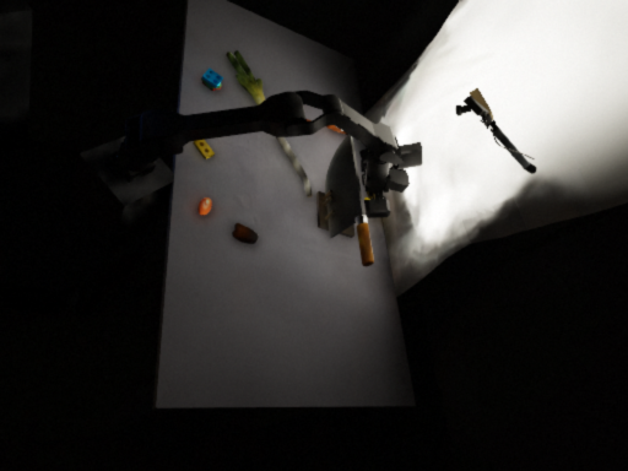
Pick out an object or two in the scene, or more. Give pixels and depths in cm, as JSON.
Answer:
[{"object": "green onion", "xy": [244, 80], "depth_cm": 119.1}, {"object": "wooden stand", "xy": [321, 225], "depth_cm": 110.2}, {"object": "large knife", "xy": [340, 183], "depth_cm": 111.2}]

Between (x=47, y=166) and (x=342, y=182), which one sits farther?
(x=47, y=166)

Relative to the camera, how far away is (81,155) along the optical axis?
864 mm

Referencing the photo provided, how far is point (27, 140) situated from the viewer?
1.311m

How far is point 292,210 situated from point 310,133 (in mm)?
283

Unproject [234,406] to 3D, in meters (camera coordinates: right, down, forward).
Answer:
(-0.147, 0.317, 0.795)

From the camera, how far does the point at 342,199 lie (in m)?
1.087

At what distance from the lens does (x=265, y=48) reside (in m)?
1.335

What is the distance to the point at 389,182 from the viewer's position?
3.559 ft

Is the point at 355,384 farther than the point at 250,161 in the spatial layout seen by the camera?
No

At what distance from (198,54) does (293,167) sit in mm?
403

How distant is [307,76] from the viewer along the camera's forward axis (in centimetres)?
138.2

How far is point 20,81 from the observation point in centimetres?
110.2

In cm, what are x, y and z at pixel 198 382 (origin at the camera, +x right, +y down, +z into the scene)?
(-21.1, 26.7, 78.1)

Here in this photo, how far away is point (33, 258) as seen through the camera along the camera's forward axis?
1.199m

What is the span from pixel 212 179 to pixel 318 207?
0.931ft

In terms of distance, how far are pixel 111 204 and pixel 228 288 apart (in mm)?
301

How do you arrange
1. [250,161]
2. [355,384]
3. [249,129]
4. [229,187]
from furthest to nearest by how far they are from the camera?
[250,161] → [229,187] → [355,384] → [249,129]
